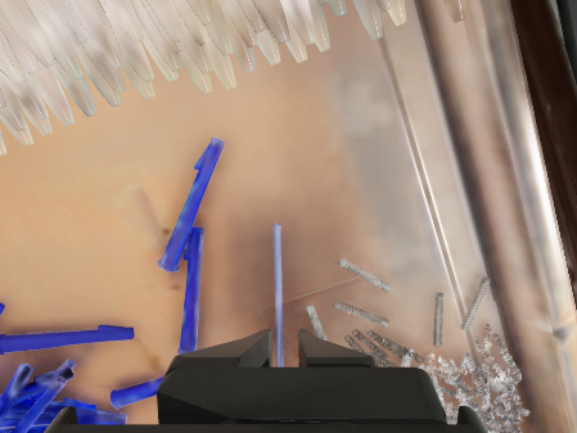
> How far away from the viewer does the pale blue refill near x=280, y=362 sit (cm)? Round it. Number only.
22
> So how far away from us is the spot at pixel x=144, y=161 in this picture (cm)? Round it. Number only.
20
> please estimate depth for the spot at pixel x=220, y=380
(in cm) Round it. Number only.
13
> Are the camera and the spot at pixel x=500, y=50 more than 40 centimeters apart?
Nope.
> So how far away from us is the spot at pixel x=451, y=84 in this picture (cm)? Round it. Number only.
19
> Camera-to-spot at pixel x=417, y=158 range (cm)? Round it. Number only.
20
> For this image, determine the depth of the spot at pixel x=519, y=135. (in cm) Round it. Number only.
17
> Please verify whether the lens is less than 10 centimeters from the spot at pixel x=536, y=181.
Nope.
